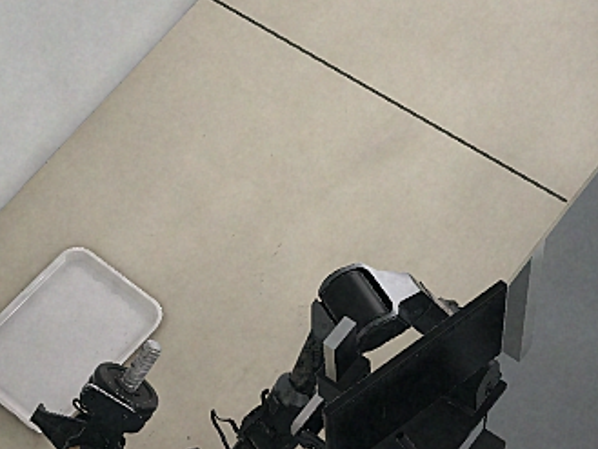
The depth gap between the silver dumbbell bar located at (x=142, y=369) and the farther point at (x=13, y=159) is 0.47 m.
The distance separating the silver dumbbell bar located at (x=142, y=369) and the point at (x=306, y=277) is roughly 0.49 m.
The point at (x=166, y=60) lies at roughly 3.02 m from the camera.
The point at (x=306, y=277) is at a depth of 2.81 m.
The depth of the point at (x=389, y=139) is 2.92 m.
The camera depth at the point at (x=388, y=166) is 2.90 m.
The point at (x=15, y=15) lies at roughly 2.64 m from the camera.
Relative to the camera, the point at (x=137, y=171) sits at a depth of 2.92 m.
